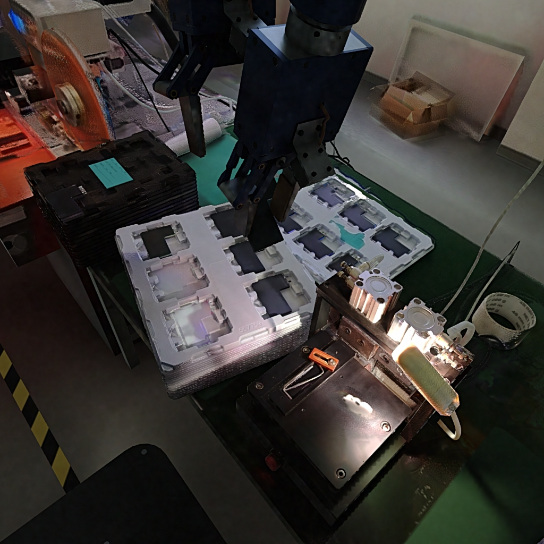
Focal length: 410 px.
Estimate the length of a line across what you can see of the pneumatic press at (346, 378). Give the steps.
Real size ~ 19.5 cm
Edges: (304, 342), (414, 436)
Apparent size = sqrt((414 - 304)**2 + (436 - 342)**2) = 145 px
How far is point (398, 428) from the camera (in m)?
0.583
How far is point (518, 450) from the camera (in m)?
0.613
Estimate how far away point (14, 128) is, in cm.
119.0
